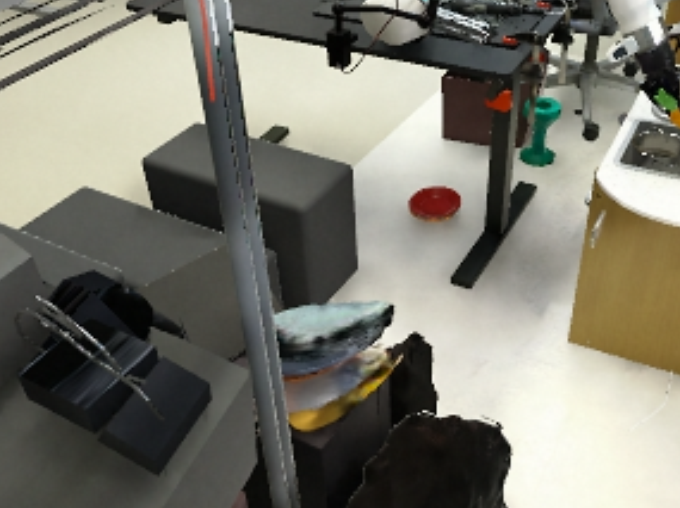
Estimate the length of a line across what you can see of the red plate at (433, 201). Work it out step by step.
Physical size ≈ 17.5 cm
Edges: (408, 202), (459, 202)
Size in pixels = 459 − 408 = 51 px
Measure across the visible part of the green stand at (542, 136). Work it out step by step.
Physical size ≈ 24.4 cm
Edges: (533, 166), (554, 100)
Size in pixels = √((554 − 533)² + (166 − 100)²) = 69 px
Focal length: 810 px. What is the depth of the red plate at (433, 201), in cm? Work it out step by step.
Distance from the camera = focal length × physical size ÷ size in pixels = 810 × 17.5 ÷ 51 = 277.9 cm
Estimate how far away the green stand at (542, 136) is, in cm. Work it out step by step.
Distance from the camera = focal length × physical size ÷ size in pixels = 810 × 24.4 ÷ 69 = 286.4 cm
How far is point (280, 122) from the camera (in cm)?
330.1
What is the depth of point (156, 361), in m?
1.038
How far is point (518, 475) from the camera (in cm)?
191.5
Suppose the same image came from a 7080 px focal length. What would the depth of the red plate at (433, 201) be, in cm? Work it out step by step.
Distance from the camera = focal length × physical size ÷ size in pixels = 7080 × 17.5 ÷ 51 = 2429.4 cm
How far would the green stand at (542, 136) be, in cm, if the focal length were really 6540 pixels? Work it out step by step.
Distance from the camera = focal length × physical size ÷ size in pixels = 6540 × 24.4 ÷ 69 = 2312.7 cm
